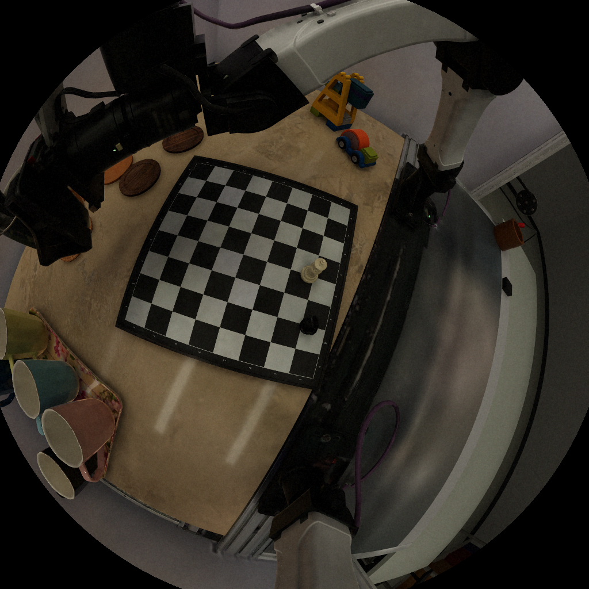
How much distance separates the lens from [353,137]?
37.1cm

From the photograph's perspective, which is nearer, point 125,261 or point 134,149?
point 134,149

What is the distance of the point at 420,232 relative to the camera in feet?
1.344

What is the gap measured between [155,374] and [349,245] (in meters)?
0.363

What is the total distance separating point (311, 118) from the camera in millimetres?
414

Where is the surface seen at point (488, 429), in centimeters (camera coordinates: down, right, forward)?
(46.9, 67.5, 43.1)

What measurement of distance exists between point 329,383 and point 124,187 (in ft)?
1.648

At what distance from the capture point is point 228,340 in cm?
27.5

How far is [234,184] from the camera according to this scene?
0.315 metres

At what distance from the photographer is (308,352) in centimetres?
29.6

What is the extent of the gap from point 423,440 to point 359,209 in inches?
19.63

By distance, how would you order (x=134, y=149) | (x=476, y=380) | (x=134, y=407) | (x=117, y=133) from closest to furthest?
(x=117, y=133)
(x=134, y=149)
(x=134, y=407)
(x=476, y=380)

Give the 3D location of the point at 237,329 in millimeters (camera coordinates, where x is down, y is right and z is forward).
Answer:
(46, -76, 280)

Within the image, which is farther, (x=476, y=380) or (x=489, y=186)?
(x=489, y=186)

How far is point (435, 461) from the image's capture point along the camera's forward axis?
32.8 centimetres

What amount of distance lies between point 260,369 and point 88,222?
29.1cm

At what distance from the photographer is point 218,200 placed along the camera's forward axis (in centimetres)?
30.4
